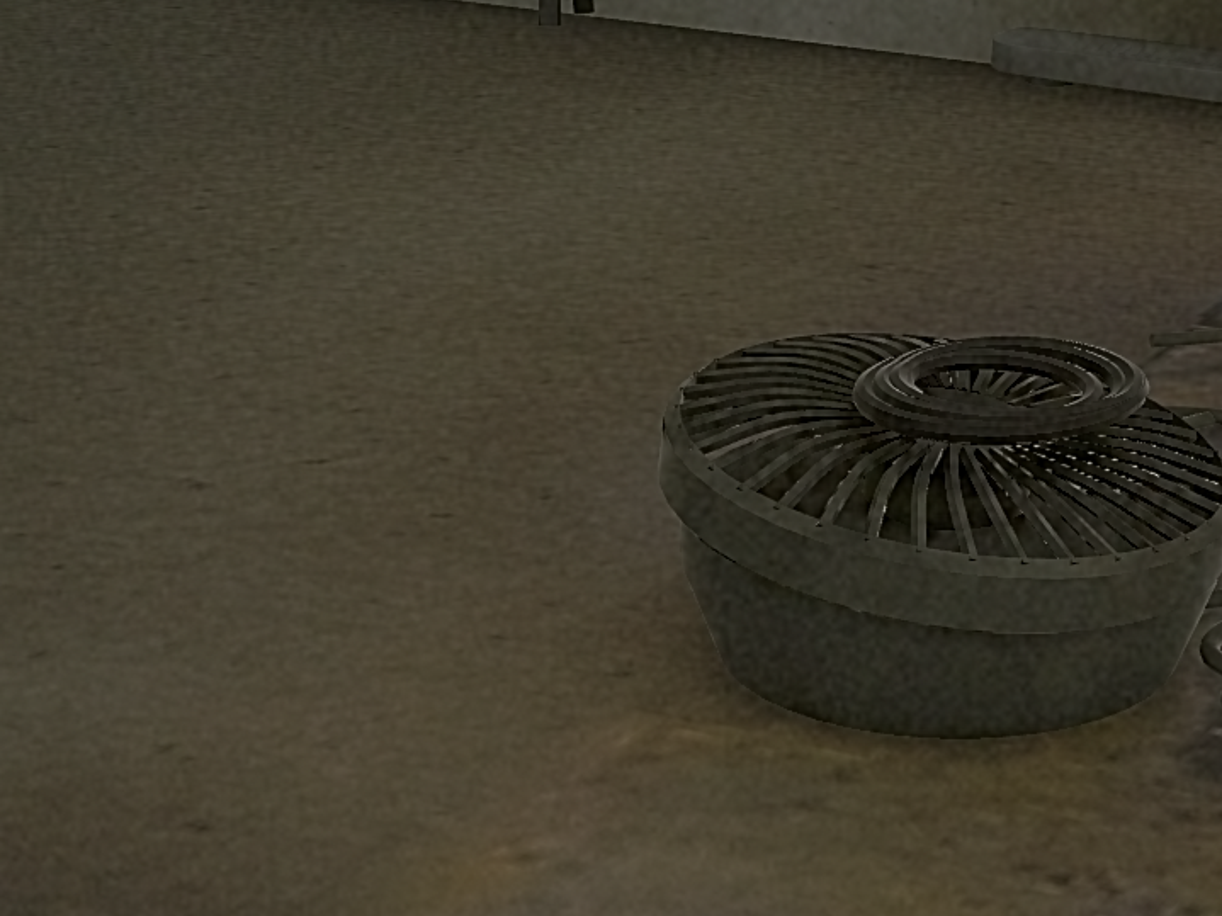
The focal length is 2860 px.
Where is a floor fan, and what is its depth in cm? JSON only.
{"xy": [840, 627], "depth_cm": 95.5}
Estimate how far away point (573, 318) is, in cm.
142.7
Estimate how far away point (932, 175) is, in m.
1.707
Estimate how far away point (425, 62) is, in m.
1.992
